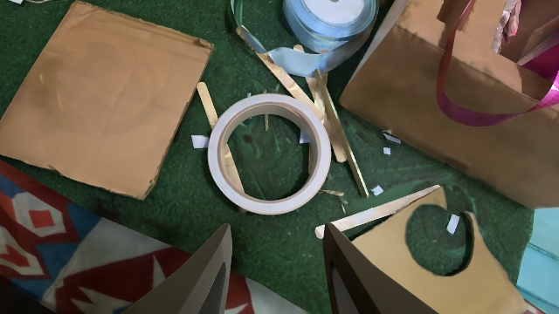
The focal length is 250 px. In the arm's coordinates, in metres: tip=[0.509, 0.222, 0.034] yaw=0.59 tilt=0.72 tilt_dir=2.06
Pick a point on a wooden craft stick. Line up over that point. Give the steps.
Wooden craft stick: pixel (331, 107)
Going straight down, the gripper lands at: (266, 223)
Error right in the picture ≈ 0.056 m
Error up in the picture ≈ 0.098 m
Picture right, in the arm's axes = (cos(yaw), sin(yaw)) = (cos(0.59), sin(0.59)) = (0.831, 0.556)
Picture up, in the arm's axes = (-sin(yaw), cos(yaw)) = (-0.556, 0.831)
Move = error right * picture right + error up * picture up = 0.056 * (0.831, 0.556) + 0.098 * (-0.556, 0.831) = (-0.008, 0.113) m
Target = tip + move = (0.509, 0.222) + (-0.008, 0.113) = (0.501, 0.335) m
Distance to move = sqrt((-0.008)^2 + 0.113^2) = 0.113 m
Lined up already (within 0.02 m)? 0.113 >= 0.02, so no
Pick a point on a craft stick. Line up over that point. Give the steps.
Craft stick: pixel (357, 221)
Going straight down, the gripper lands at: (266, 223)
Error right in the picture ≈ 0.077 m
Error up in the picture ≈ 0.002 m
Picture right, in the arm's axes = (cos(yaw), sin(yaw)) = (cos(0.59), sin(0.59)) = (0.831, 0.556)
Picture up, in the arm's axes = (-sin(yaw), cos(yaw)) = (-0.556, 0.831)
Move = error right * picture right + error up * picture up = 0.077 * (0.831, 0.556) + 0.002 * (-0.556, 0.831) = (0.063, 0.044) m
Target = tip + move = (0.509, 0.222) + (0.063, 0.044) = (0.572, 0.266) m
Distance to move = sqrt(0.063^2 + 0.044^2) = 0.077 m
Lined up already (within 0.02 m)? 0.077 >= 0.02, so no
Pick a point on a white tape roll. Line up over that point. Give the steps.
White tape roll: pixel (287, 106)
Going straight down, the gripper lands at: (266, 223)
Error right in the picture ≈ 0.017 m
Error up in the picture ≈ 0.095 m
Picture right, in the arm's axes = (cos(yaw), sin(yaw)) = (cos(0.59), sin(0.59)) = (0.831, 0.556)
Picture up, in the arm's axes = (-sin(yaw), cos(yaw)) = (-0.556, 0.831)
Move = error right * picture right + error up * picture up = 0.017 * (0.831, 0.556) + 0.095 * (-0.556, 0.831) = (-0.039, 0.088) m
Target = tip + move = (0.509, 0.222) + (-0.039, 0.088) = (0.470, 0.310) m
Distance to move = sqrt((-0.039)^2 + 0.088^2) = 0.096 m
Lined up already (within 0.02 m)? 0.096 >= 0.02, so no
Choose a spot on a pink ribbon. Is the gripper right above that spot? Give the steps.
Pink ribbon: pixel (474, 118)
Going straight down, the gripper lands at: (266, 223)
Error right in the picture ≈ 0.106 m
Error up in the picture ≈ 0.057 m
Picture right, in the arm's axes = (cos(yaw), sin(yaw)) = (cos(0.59), sin(0.59)) = (0.831, 0.556)
Picture up, in the arm's axes = (-sin(yaw), cos(yaw)) = (-0.556, 0.831)
Move = error right * picture right + error up * picture up = 0.106 * (0.831, 0.556) + 0.057 * (-0.556, 0.831) = (0.056, 0.106) m
Target = tip + move = (0.509, 0.222) + (0.056, 0.106) = (0.565, 0.328) m
Distance to move = sqrt(0.056^2 + 0.106^2) = 0.120 m
Lined up (within 0.02 m)? 0.120 >= 0.02, so no
